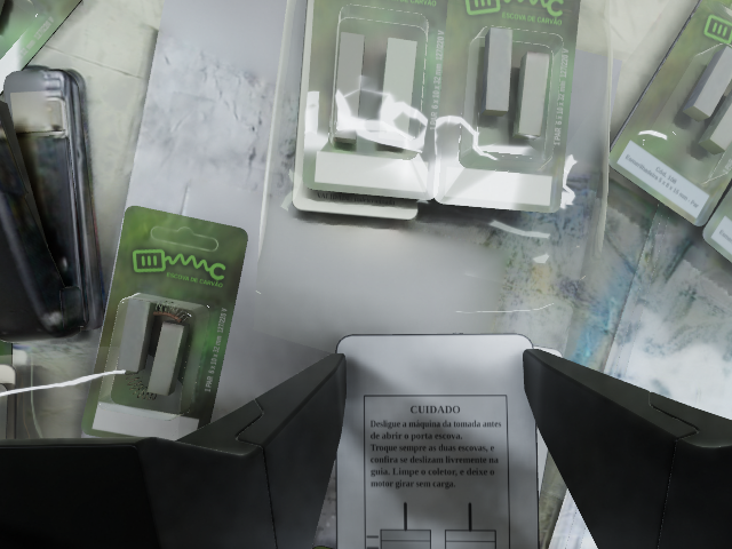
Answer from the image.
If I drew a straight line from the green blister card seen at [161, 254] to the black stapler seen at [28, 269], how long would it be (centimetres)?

4.4

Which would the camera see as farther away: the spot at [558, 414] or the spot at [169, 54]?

spot at [169, 54]

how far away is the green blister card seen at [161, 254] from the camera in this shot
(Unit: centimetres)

17.8

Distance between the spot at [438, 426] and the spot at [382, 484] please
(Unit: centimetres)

2.2

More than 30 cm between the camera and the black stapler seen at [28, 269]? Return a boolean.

False

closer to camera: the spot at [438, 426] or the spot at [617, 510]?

spot at [617, 510]

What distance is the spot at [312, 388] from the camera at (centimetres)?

7.8

